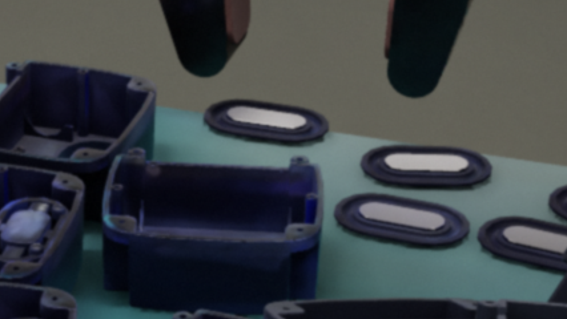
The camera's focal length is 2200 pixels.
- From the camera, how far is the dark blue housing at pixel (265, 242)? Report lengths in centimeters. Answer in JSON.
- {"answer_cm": 75.2}
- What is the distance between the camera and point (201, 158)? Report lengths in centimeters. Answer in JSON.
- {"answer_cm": 86.7}
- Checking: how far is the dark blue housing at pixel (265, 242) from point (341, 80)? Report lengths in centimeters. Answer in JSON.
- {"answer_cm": 187.7}
